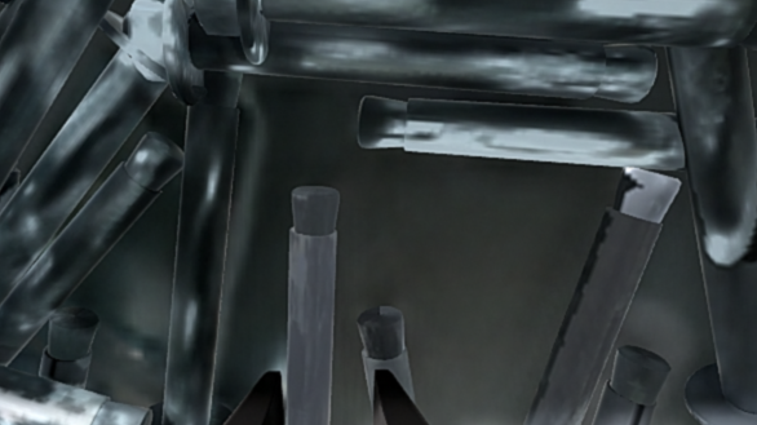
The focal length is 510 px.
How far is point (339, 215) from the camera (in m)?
0.106
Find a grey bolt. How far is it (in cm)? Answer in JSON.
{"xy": [385, 328], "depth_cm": 10.1}
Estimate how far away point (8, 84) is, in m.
0.072
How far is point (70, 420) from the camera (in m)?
0.088
